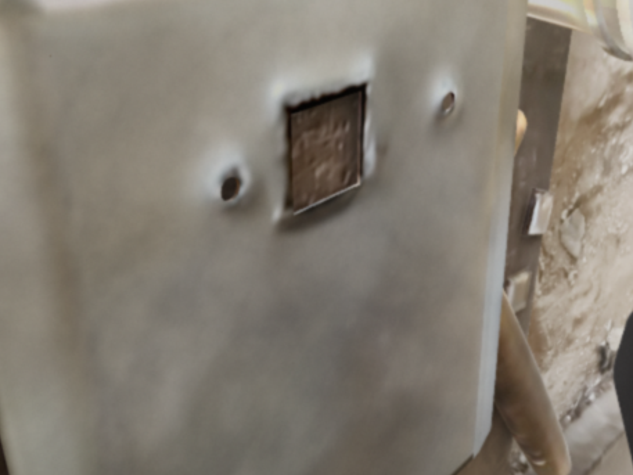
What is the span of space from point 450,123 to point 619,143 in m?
0.454

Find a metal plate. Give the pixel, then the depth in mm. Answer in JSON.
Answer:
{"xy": [130, 79], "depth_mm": 108}

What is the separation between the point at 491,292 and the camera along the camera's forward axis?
0.719 feet

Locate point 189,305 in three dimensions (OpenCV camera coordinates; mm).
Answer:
(-21, 11, 131)

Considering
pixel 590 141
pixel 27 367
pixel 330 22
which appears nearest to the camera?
pixel 27 367

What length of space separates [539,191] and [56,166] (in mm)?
314

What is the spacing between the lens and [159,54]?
4.37 inches

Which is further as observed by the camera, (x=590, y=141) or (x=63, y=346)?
(x=590, y=141)

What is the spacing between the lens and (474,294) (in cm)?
21.1

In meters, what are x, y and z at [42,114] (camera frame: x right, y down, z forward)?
(-0.035, -0.016, 0.100)

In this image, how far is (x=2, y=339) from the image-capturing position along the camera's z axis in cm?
10.9

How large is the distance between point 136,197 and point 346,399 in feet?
0.274

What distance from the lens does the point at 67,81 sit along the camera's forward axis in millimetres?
101

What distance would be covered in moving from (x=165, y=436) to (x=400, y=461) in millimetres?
89

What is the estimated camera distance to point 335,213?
0.156 meters

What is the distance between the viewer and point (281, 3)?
126 millimetres

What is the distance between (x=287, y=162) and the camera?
0.458 ft
